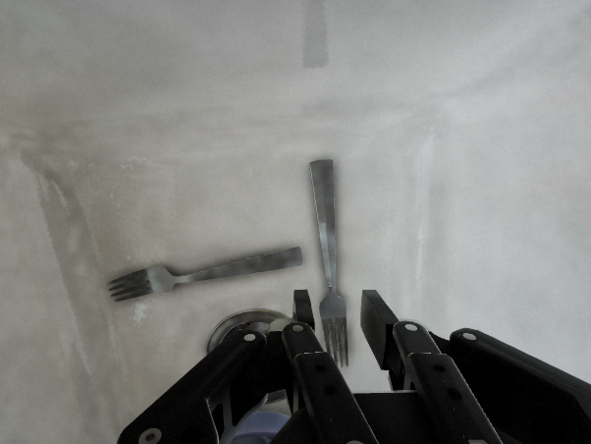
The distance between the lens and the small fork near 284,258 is 0.302 meters.
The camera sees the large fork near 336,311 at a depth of 0.324 meters.
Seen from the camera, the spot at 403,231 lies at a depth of 0.309 meters.
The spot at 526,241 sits 0.215 meters from the camera.
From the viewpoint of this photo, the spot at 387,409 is 0.085 meters away.
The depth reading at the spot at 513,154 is 0.218 meters.
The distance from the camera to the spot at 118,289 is 0.295 meters.
